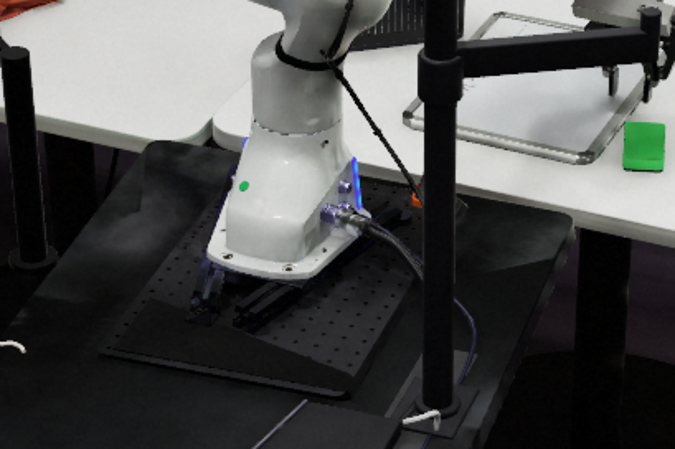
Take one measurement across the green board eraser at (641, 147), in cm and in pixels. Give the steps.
True size ≈ 5.6 cm
Edges: (623, 147), (665, 147)
Size in pixels = 665 - 623 = 42 px
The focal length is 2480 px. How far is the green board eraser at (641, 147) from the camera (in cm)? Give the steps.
Distance = focal length × true size / size in pixels = 2480 × 5.6 / 42 = 330.7 cm
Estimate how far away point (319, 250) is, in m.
2.982
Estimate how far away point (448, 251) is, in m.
2.674
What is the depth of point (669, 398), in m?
4.135
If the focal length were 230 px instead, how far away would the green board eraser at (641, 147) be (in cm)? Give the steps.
Distance = focal length × true size / size in pixels = 230 × 5.6 / 42 = 30.7 cm
